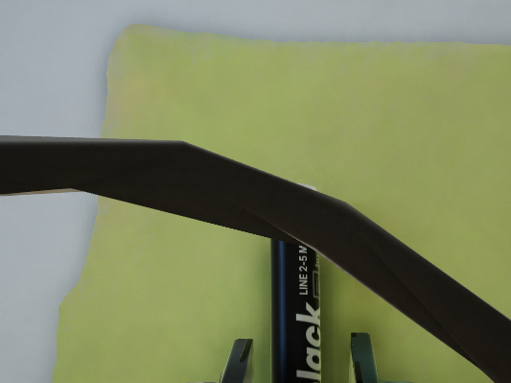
Q: Distance, please: fingertips to the spot at (83, 108).
A: 14.1cm
Q: Is the spot at (47, 80) rightward of where the gripper currently is? Reply YES or NO.
A: NO
Q: Suppose you drive the end effector forward by 10cm. Would you still come up short of the spot at (47, 80)? Reply YES or NO.
A: NO
Q: Operator question: how far should I jog the arm left/right and up/down to center on the spot at (295, 11)?
A: Left 0.2cm, up 12.0cm
Q: In the approach direction, what's the distance between the fingertips and the spot at (295, 11)?
A: 9.6cm
Q: Estimate the vertical offset, in the gripper frame, from the end-effector axis to the spot at (47, 80).
A: Up 9.1cm
